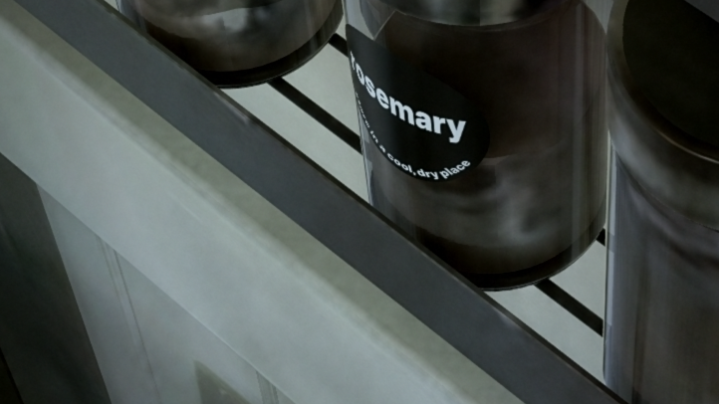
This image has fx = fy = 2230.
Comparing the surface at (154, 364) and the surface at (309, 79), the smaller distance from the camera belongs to the surface at (309, 79).
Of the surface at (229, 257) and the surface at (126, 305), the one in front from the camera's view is the surface at (229, 257).
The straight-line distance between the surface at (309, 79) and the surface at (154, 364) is 327mm.
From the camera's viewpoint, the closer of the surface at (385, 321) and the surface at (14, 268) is the surface at (385, 321).
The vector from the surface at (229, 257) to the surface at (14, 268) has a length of 299mm.
